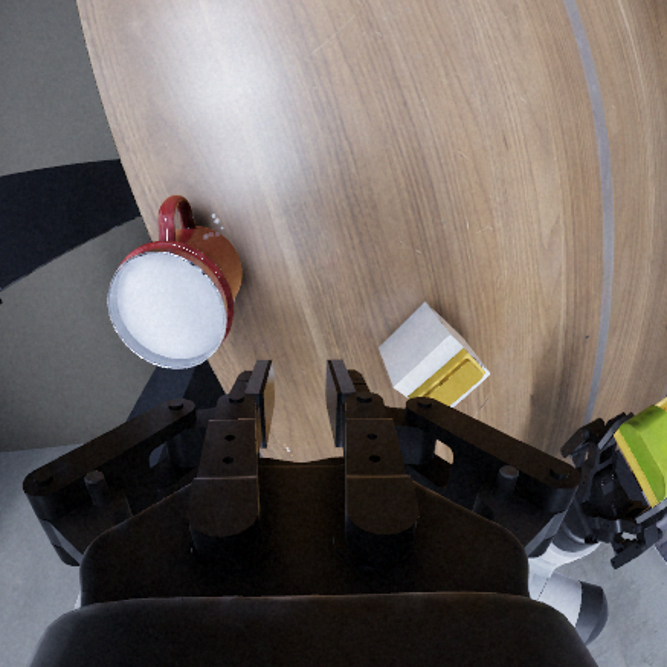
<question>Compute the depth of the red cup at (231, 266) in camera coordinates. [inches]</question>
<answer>The depth is 10.2 in.</answer>
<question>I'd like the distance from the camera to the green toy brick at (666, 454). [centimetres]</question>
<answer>Approximately 14.5 cm.</answer>
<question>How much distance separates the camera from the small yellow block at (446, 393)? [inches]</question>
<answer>11.1 in or so.</answer>
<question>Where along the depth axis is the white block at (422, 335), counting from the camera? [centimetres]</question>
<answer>About 30.3 cm.</answer>
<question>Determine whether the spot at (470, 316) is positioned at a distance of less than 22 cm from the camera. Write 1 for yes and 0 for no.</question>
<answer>0</answer>
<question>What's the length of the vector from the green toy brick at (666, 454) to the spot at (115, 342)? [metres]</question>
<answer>I get 1.584 m.</answer>
